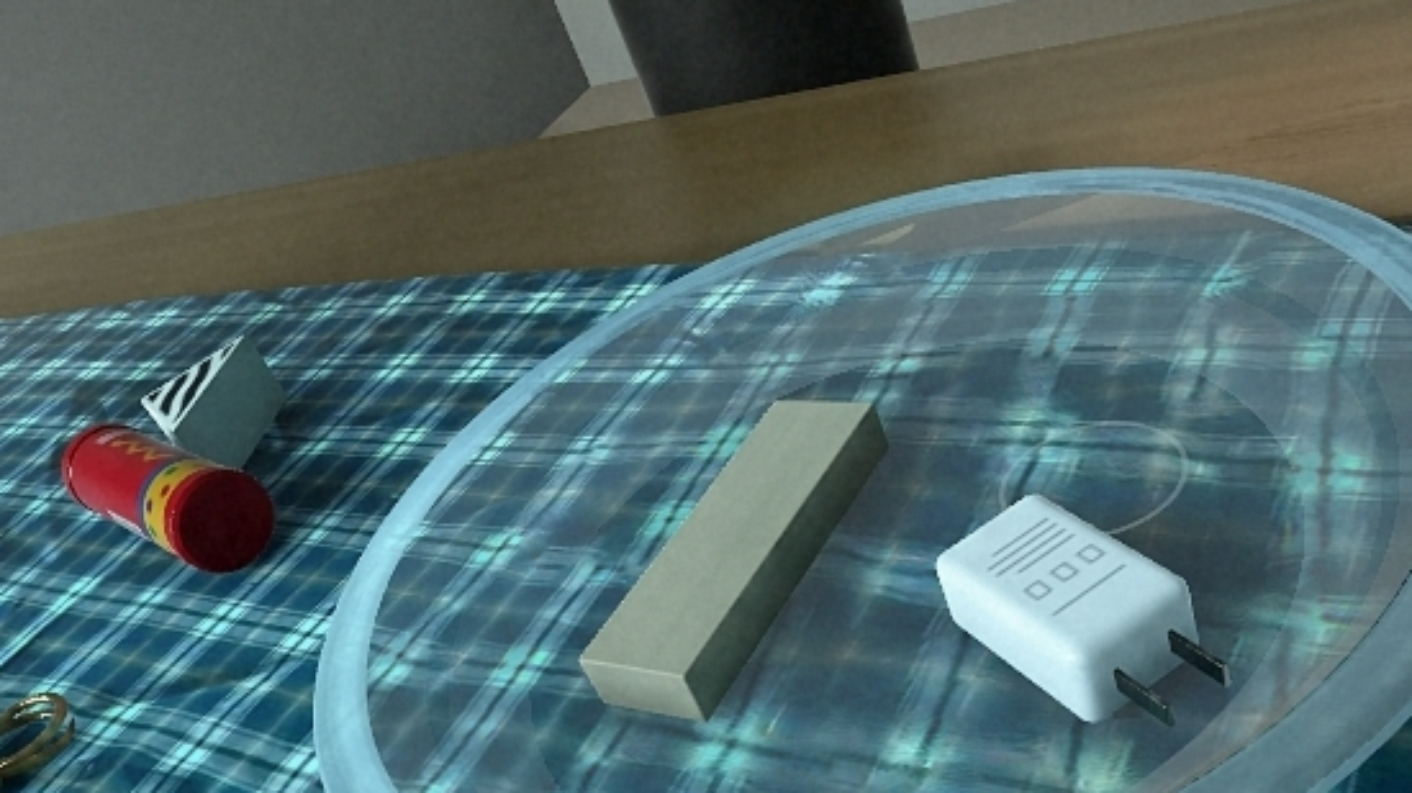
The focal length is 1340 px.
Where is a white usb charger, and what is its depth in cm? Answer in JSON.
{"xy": [1048, 581], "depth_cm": 23.7}
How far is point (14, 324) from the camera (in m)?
0.661
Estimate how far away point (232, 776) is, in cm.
31.2
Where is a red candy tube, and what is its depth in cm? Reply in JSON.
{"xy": [240, 514], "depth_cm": 38.0}
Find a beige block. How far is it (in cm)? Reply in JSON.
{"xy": [750, 560], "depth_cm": 28.0}
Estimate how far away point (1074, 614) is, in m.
0.228
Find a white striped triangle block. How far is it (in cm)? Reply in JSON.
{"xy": [234, 396], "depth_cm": 44.4}
